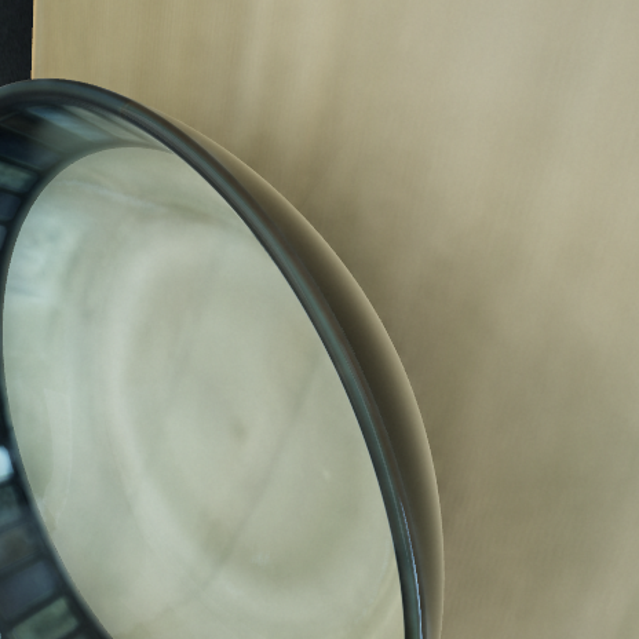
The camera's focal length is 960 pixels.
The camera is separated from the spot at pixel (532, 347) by two hundred sixteen millimetres.
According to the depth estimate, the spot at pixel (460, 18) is two hundred nine millimetres from the camera.
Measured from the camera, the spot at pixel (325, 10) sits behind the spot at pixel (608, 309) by thirty-four millimetres.
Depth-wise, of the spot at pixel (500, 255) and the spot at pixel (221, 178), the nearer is the spot at pixel (221, 178).
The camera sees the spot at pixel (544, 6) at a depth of one hundred ninety-four millimetres.
